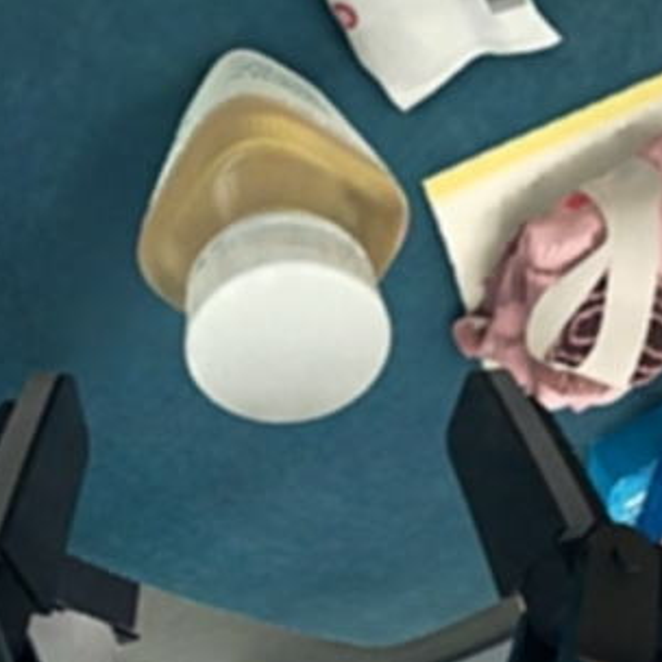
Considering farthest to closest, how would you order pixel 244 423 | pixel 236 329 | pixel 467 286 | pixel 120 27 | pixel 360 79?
pixel 244 423
pixel 467 286
pixel 360 79
pixel 120 27
pixel 236 329

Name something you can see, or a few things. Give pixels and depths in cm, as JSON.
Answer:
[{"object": "pink fabric", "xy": [584, 295], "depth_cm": 22.8}]

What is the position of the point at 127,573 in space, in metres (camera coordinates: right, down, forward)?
(-0.204, 0.264, 0.474)

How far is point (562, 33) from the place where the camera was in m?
0.221

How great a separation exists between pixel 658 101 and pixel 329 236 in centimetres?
28.1

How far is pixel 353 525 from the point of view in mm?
455

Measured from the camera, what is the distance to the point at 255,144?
3.85 inches

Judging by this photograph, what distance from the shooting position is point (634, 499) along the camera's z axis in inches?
16.98

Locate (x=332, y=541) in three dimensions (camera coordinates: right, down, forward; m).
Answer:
(0.007, 0.202, 0.468)

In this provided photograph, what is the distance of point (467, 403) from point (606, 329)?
16.8cm

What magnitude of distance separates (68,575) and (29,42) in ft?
2.069

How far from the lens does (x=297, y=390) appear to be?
3.68 inches

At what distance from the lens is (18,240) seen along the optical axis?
9.44 inches

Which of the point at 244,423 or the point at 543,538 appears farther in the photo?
the point at 244,423

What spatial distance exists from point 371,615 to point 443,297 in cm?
50.0

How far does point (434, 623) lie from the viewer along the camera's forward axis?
68.2cm

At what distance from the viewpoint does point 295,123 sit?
0.340 ft

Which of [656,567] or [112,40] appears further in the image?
[112,40]
